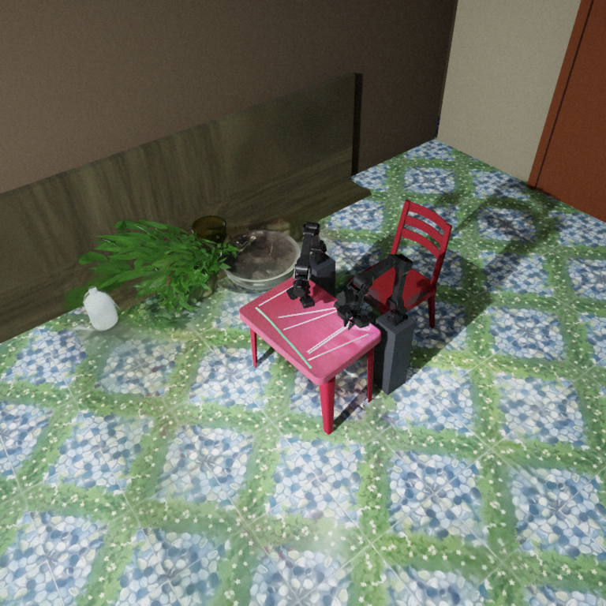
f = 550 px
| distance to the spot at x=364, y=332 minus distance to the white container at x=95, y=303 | -0.62m |
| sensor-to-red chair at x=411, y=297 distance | 3.09m |
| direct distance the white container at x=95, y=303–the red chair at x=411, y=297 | 1.89m |
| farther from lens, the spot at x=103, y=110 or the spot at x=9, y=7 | the spot at x=103, y=110 |
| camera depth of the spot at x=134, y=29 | 2.95m |
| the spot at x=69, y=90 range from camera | 2.91m |
